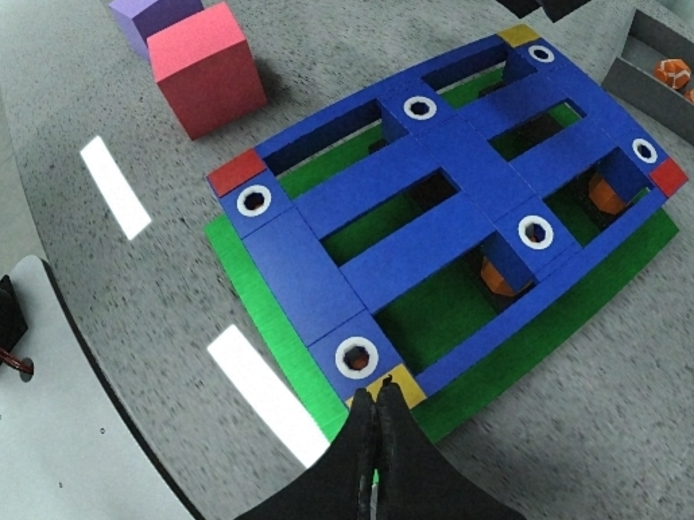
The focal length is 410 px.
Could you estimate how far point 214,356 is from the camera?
0.691 ft

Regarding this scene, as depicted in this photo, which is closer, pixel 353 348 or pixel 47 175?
pixel 353 348

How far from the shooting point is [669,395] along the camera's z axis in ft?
0.573

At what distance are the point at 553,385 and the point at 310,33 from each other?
30.7 cm

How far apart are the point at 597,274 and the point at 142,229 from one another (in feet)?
0.912

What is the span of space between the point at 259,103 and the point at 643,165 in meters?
0.238

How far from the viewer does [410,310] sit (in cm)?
20.5

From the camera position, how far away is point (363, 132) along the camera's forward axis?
250 millimetres

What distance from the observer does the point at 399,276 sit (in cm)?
15.1

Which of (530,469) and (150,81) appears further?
(150,81)

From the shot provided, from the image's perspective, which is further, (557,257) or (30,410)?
(30,410)

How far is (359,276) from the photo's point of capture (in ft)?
0.500

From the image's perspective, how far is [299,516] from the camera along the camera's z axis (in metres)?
0.052

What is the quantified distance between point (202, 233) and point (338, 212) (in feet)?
0.371

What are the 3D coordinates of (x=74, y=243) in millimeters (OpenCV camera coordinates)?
(-193, -15, 250)

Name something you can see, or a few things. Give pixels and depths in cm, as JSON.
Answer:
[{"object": "bin", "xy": [628, 55], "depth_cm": 26.9}, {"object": "pink block", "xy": [186, 76], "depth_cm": 22.1}]

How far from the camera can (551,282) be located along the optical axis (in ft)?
0.473

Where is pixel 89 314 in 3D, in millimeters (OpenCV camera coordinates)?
(-165, 32, 228)
